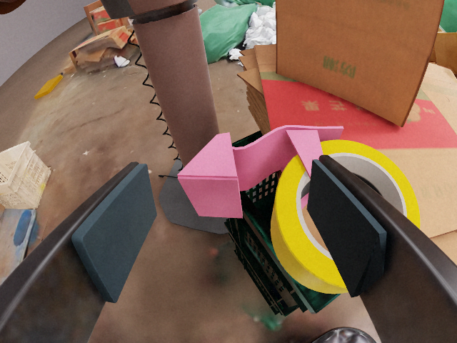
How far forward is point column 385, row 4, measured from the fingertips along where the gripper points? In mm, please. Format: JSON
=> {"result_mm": 125}
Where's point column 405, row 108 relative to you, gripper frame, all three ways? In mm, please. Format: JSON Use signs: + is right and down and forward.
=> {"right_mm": 204, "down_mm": -28, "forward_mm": 143}
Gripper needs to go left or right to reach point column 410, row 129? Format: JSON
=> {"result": "right"}
